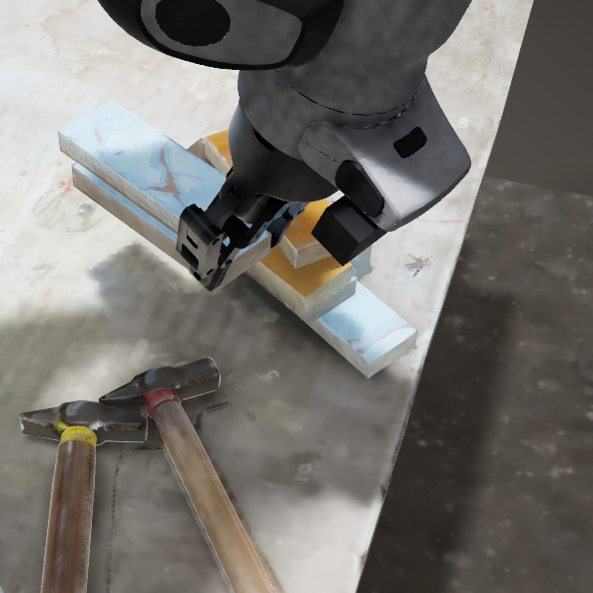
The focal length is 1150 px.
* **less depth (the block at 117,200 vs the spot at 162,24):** The spot at 162,24
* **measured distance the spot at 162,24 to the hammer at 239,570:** 14.8 in
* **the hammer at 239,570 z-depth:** 28.9 in
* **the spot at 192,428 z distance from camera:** 31.8 in
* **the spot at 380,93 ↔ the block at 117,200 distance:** 11.0 in
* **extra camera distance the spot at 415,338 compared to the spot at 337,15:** 15.3 in
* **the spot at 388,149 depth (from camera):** 22.9 in
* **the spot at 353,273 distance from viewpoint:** 37.0 in
